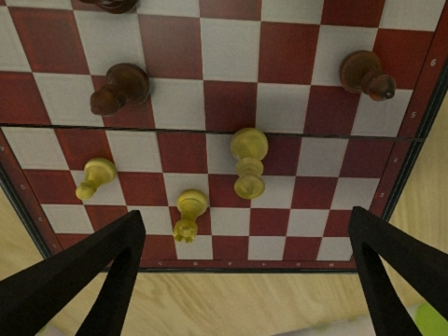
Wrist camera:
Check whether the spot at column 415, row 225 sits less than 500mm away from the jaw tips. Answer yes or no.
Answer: yes
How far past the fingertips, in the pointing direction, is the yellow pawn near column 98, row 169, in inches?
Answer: 3.2in ahead.
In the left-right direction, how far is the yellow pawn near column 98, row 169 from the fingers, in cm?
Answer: 10.8cm to the left.
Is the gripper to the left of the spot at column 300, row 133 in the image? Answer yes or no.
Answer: yes
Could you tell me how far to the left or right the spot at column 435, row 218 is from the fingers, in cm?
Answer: Close to 19.3cm to the right.
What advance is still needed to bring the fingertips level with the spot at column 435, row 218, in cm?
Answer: 12.0cm more.
